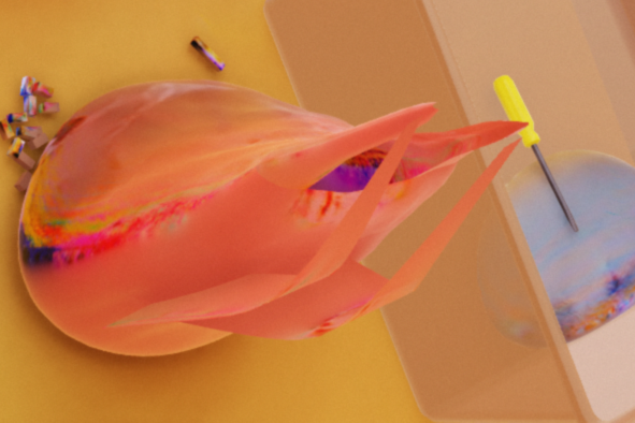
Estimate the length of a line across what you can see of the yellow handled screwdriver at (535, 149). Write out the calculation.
Physical size ≈ 9.5 cm
Opposite edges: (499, 77), (576, 231)
Size in the image = √((576 - 499)² + (231 - 77)²) = 172 px
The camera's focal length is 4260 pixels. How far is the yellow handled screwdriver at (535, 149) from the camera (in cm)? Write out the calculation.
Depth = focal length · physical size / size in the image = 4260 · 9.5 / 172 = 235.3 cm
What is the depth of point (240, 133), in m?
2.04
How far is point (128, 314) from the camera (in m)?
2.04
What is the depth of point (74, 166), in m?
2.09
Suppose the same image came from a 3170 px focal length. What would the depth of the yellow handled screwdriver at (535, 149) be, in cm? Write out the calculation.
Depth = focal length · physical size / size in the image = 3170 · 9.5 / 172 = 175.1 cm
